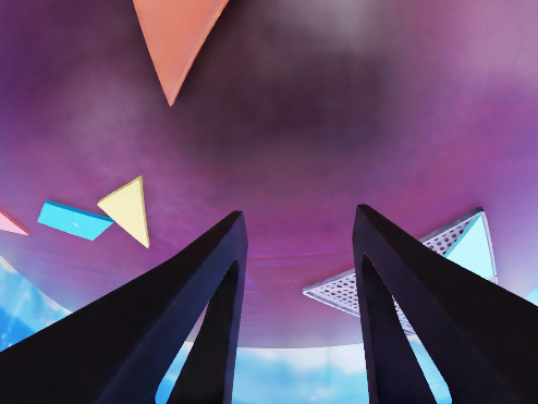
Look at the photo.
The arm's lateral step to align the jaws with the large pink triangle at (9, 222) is 0.311 metres to the left.
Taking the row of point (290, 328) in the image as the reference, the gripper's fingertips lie above it.
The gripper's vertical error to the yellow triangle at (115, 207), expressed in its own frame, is 0.028 metres down.
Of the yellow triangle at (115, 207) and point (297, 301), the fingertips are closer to the yellow triangle at (115, 207).
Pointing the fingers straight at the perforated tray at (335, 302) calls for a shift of 0.032 metres to the right and 0.157 metres down.
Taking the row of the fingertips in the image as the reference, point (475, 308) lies below it.
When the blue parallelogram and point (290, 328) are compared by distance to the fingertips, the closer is the blue parallelogram.
